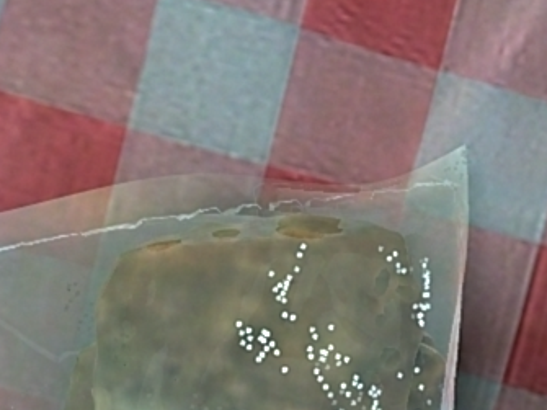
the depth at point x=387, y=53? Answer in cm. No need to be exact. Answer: 17 cm
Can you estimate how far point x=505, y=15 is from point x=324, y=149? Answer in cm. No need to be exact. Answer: 5 cm
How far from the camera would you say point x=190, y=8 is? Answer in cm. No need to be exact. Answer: 17 cm
